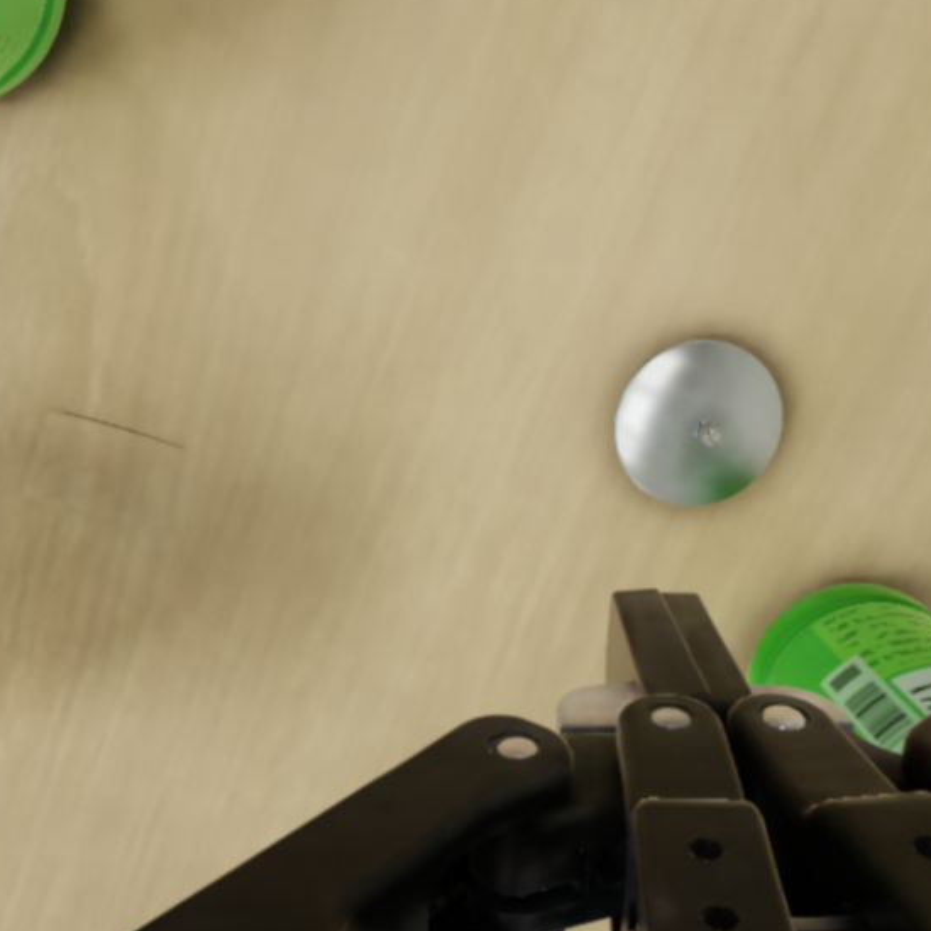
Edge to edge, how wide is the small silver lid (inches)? The small silver lid: about 2.0 inches.
